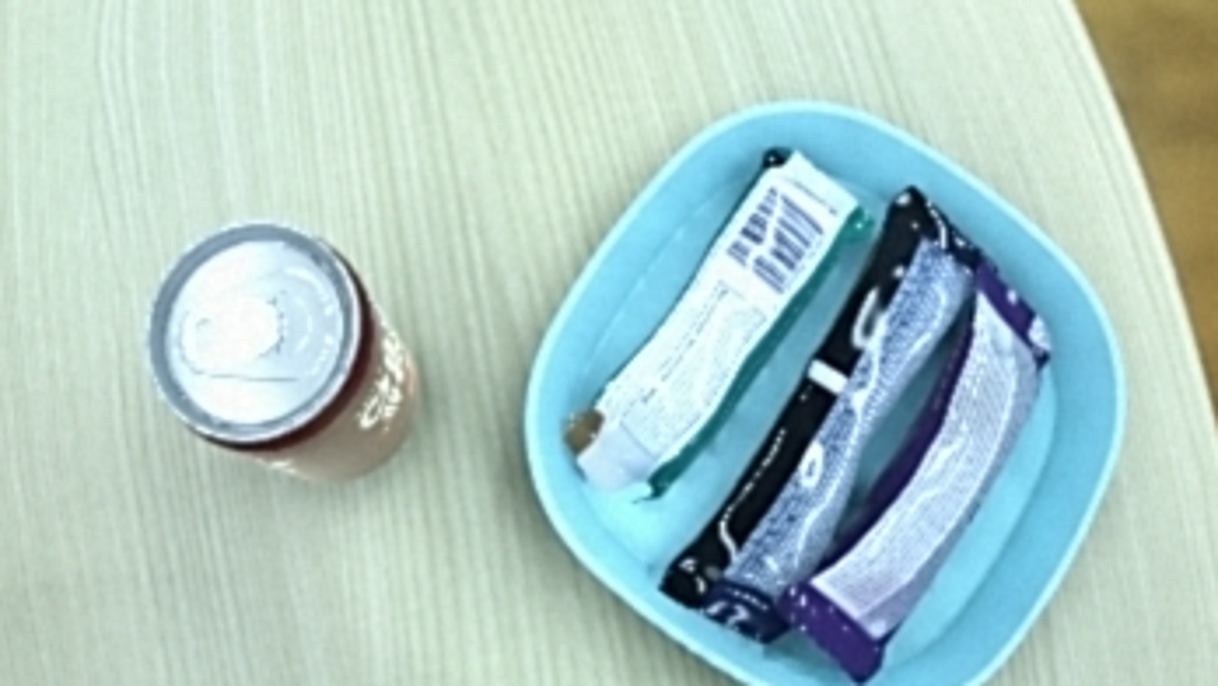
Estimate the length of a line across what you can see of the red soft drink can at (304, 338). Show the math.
Real size ≈ 5.5 cm
Edges: (203, 441), (363, 280)
Size in pixels = √((363 - 203)² + (441 - 280)²) = 227 px
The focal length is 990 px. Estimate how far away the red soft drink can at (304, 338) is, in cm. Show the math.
Distance from the camera = focal length · real size / size in pixels = 990 · 5.5 / 227 = 24.0 cm
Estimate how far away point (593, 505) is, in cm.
32.2
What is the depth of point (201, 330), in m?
0.23
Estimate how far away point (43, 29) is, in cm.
35.1
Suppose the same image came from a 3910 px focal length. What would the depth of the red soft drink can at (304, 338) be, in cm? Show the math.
Distance from the camera = focal length · real size / size in pixels = 3910 · 5.5 / 227 = 94.7 cm
